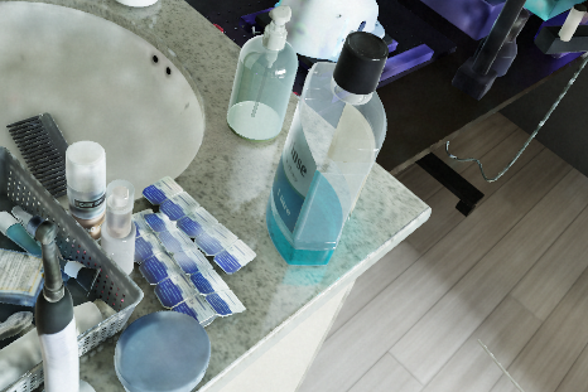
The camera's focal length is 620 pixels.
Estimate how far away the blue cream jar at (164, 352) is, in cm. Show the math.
Real span ≈ 8.1 cm
Edge pixels: (126, 391), (196, 321)
Span in pixels = √((196 − 126)² + (391 − 321)²) = 99 px
Depth = focal length × real span / span in pixels = 620 × 8.1 / 99 = 50.7 cm
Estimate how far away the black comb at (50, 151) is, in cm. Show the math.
Real span ≈ 5.3 cm
Edge pixels: (31, 162), (66, 143)
Span in pixels = √((66 − 31)² + (162 − 143)²) = 40 px
Depth = focal length × real span / span in pixels = 620 × 5.3 / 40 = 82.2 cm
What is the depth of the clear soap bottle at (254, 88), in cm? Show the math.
Real span ≈ 7.0 cm
Edge pixels: (233, 83), (289, 96)
Span in pixels = √((289 − 233)² + (96 − 83)²) = 57 px
Depth = focal length × real span / span in pixels = 620 × 7.0 / 57 = 76.1 cm
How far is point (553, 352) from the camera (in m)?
1.731
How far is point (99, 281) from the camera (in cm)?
60.5
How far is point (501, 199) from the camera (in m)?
2.106
